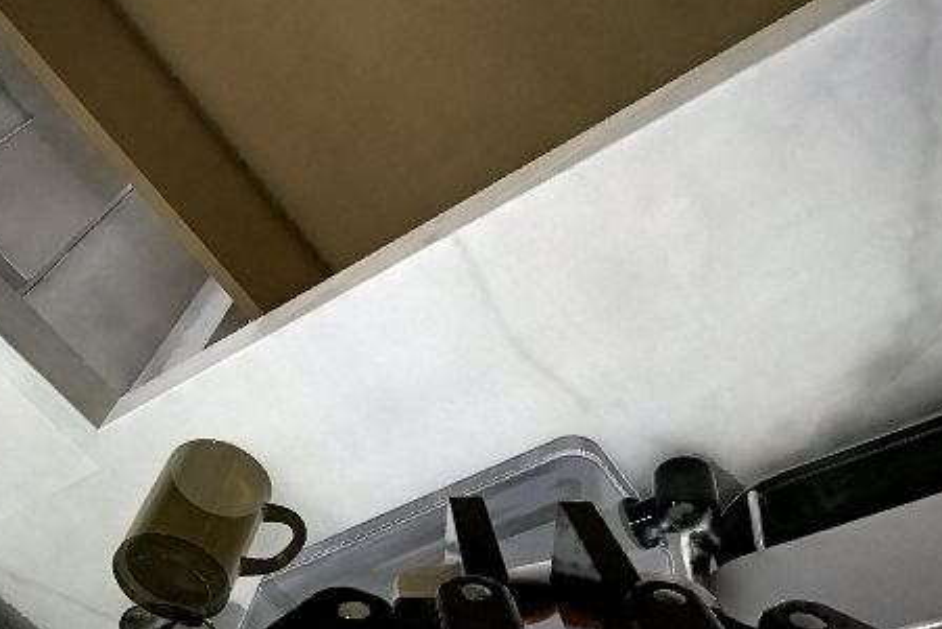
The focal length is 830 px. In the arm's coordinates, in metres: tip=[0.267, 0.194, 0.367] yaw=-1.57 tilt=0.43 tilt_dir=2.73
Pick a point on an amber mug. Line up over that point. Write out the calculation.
Amber mug: pixel (195, 561)
Spot straight below the gripper: (559, 14)
Gap right in the picture ≈ -0.154 m
Gap up in the picture ≈ -0.223 m
Picture right, in the arm's axes = (cos(yaw), sin(yaw)) = (cos(-1.57), sin(-1.57)) = (0.001, -1.000)
Picture up, in the arm's axes = (-sin(yaw), cos(yaw)) = (1.000, 0.001)
Move = gap right × picture right + gap up × picture up = -0.154 × (0.001, -1.000) + (-0.223) × (1.000, 0.001) = (-0.223, 0.154) m
New position = tip + move = (0.267, 0.194) + (-0.223, 0.154) = (0.044, 0.348) m
Distance to move = √((-0.223)² + 0.154²) = 0.271 m
Lined up to begin with (within 0.02 m)? 0.271 ≥ 0.02, so no
